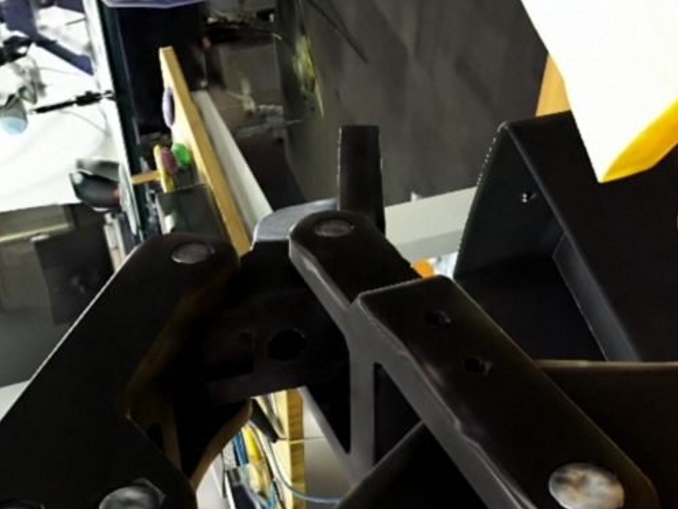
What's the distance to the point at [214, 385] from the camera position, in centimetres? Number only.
12.3
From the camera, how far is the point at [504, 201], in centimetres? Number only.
45.0
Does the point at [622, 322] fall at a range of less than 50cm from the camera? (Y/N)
Y
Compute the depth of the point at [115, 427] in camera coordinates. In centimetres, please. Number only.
8.9
